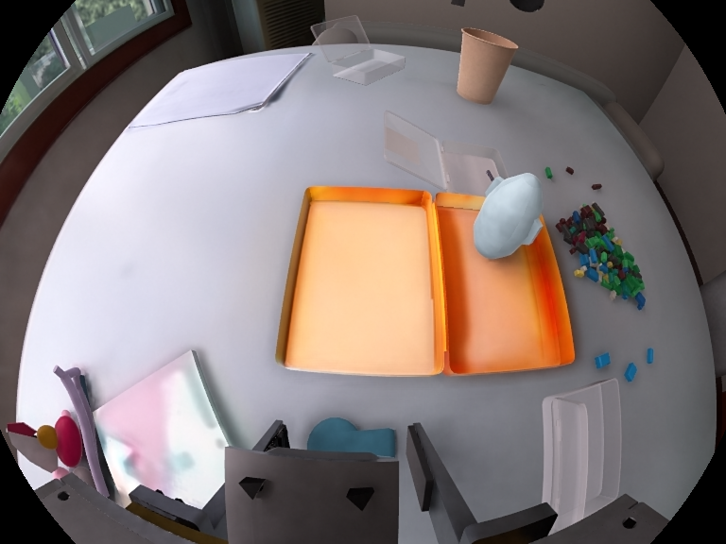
1. Not the pixel distance, the real one: how far is the lavender curved toy @ column 79, row 382 from the orange rectangular container @ column 348, row 314 in cm? Return JSON.
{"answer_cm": 24.7}
2. Tell me the distance from the viewpoint to the lavender curved toy @ column 79, row 382. Give it in cm. Return JSON.
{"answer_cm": 12.8}
3. Camera-to-point column 507, row 520 range in cm? Return JSON.
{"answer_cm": 4.2}
4. Hey, which is nearer the camera, the beige paper cup @ column 480, row 85 or the pale rounded toy @ column 505, row 206? Return JSON.
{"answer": "pale rounded toy"}
5. Would you say point column 386, row 310 or the clear plastic box @ column 345, row 42 is farther from the camera? Return JSON.
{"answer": "clear plastic box @ column 345, row 42"}
6. Find the distance between the orange rectangular container @ column 348, row 314 and the camera. Give it in cm. Return JSON.
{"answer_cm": 16.8}
